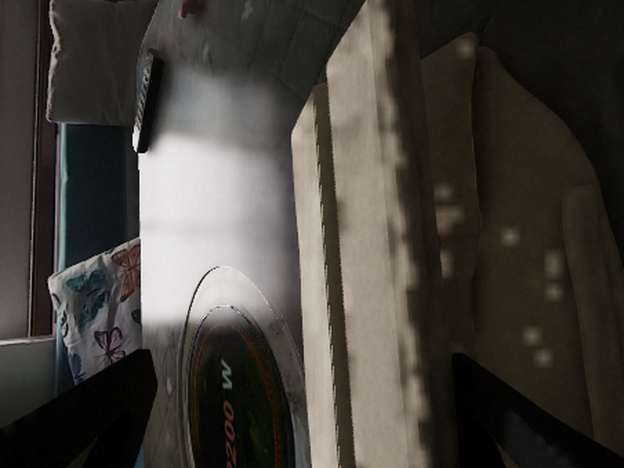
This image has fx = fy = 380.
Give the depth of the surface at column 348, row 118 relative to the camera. 15.7 centimeters
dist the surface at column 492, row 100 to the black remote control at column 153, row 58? 53.4 centimeters
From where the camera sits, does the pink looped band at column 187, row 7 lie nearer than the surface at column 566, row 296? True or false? false
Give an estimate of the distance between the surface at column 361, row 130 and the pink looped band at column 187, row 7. 41.1 centimeters
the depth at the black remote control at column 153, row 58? 55.7 centimeters
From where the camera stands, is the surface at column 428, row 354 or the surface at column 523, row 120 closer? the surface at column 428, row 354
